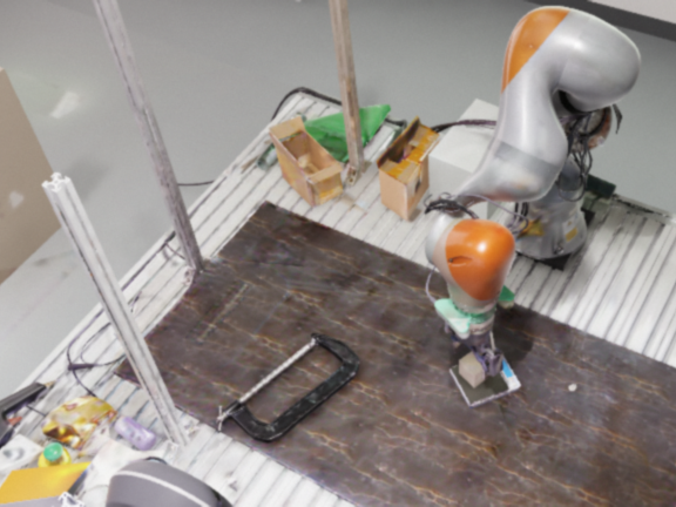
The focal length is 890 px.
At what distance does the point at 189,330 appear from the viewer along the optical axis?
2103 millimetres

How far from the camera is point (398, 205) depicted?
7.388 feet

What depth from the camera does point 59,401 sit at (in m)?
2.025

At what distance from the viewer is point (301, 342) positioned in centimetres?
205.0

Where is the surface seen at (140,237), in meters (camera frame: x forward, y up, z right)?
(3.340, 0.059, -0.732)

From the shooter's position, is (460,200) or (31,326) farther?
(31,326)

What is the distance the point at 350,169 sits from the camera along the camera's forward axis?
2.368m

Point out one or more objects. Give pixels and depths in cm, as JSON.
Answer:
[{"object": "open carton", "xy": [309, 160], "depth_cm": 241.8}, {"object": "purple cylinder", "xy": [127, 423], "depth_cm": 191.8}, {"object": "gold packet", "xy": [87, 419], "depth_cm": 193.1}]

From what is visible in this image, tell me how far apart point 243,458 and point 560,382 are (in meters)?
0.696

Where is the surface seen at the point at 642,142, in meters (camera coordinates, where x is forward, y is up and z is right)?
(3.414, 0.429, 1.178)

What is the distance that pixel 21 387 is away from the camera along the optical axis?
2.049 metres

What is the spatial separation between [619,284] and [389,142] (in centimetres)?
74.9

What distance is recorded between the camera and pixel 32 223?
327.7 centimetres

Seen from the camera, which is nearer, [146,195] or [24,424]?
[24,424]

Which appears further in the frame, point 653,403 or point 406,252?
point 406,252

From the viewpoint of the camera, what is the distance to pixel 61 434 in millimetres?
1926

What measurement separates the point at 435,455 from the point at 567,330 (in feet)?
1.418

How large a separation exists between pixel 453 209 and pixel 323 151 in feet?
2.472
